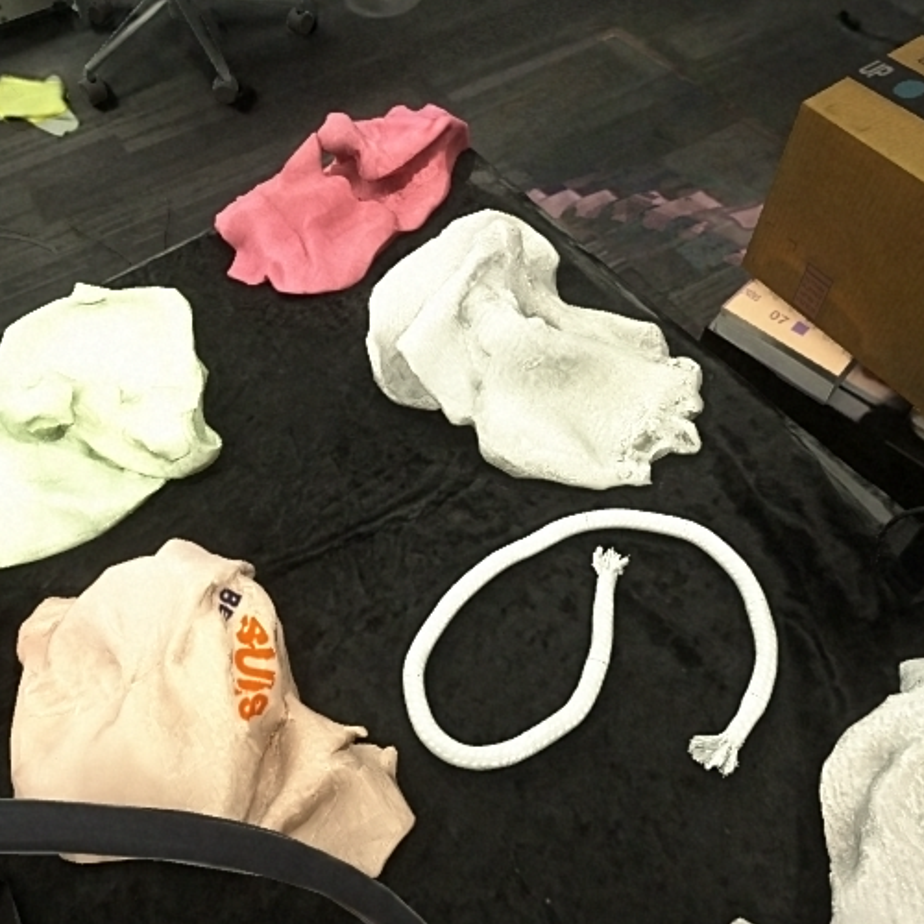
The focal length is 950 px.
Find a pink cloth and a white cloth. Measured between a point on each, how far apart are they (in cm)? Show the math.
Pink cloth: at (326, 246), depth ≈ 82.1 cm
White cloth: at (490, 309), depth ≈ 66.4 cm
Difference across the image ≈ 14.1 cm
Depth difference = 82.1 - 66.4 = 15.7 cm
Distance = sqrt(difference across the image^2 + depth difference^2) = sqrt(14.1^2 + 15.7^2) = 21.1 cm
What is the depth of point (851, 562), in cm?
62.8
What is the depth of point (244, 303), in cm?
81.8
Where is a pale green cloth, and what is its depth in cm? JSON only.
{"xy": [93, 422], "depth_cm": 70.6}
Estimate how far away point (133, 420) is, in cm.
70.0
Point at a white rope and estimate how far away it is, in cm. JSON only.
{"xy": [414, 688], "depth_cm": 58.9}
